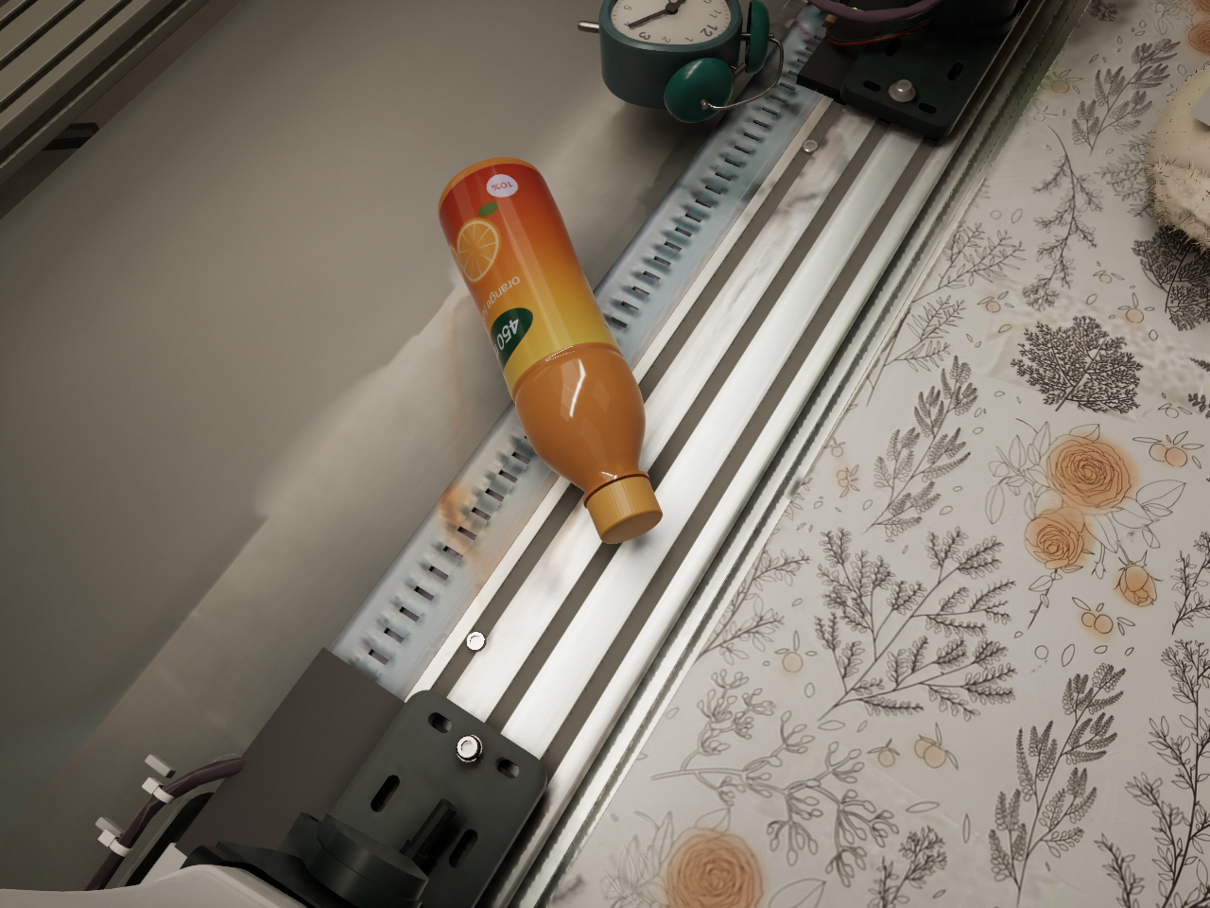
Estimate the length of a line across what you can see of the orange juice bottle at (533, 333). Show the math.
Physical span ≈ 5.5 cm
Opposite edges: (494, 351), (598, 306)
Apparent span = sqrt((598 - 494)^2 + (351 - 306)^2) = 113 px
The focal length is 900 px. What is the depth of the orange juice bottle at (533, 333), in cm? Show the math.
Distance = focal length * physical span / apparent span = 900 * 5.5 / 113 = 43.8 cm
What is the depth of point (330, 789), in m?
0.386
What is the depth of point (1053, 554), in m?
0.423
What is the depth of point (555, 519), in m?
0.445
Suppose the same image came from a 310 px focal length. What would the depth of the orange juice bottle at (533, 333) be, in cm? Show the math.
Distance = focal length * physical span / apparent span = 310 * 5.5 / 113 = 15.1 cm
